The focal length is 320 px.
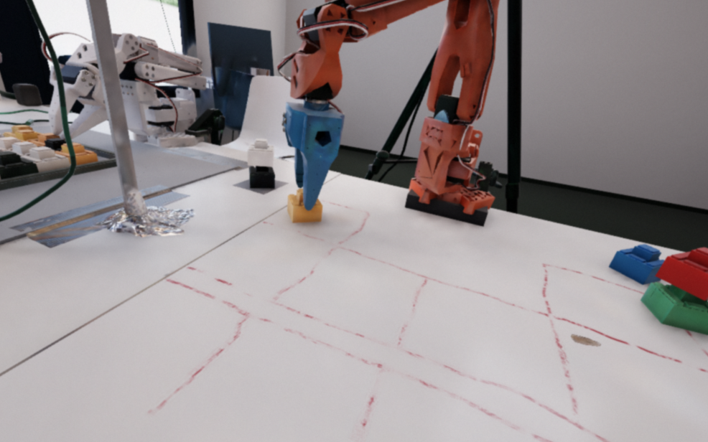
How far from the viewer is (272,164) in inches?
16.19

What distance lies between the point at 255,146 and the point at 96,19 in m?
0.20

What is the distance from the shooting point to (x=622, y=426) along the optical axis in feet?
0.56

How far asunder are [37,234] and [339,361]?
27.8cm

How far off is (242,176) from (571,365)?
16.66 inches

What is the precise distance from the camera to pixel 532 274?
30.3 centimetres

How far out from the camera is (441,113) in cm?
35.7

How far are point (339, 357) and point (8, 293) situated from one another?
21.6 centimetres

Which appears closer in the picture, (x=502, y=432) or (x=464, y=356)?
(x=502, y=432)

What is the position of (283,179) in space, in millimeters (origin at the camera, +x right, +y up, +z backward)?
(-103, 61, -466)

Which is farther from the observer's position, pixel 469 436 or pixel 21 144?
pixel 21 144

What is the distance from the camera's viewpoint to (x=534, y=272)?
30.8cm

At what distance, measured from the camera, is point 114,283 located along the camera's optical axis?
22.2cm

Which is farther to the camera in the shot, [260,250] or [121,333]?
[260,250]

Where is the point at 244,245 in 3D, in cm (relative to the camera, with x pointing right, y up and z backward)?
(-9.9, -2.2, -28.7)

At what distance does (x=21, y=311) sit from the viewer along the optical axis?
190 mm

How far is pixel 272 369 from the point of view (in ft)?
0.57
